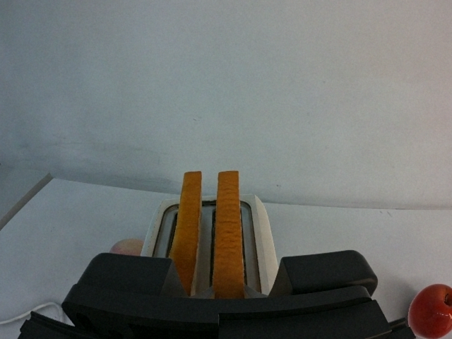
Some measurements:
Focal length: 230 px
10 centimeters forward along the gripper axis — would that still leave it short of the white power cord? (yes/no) No.
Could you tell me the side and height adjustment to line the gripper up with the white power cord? 27.0 centimeters left and 19.4 centimeters down to line up with the white power cord.
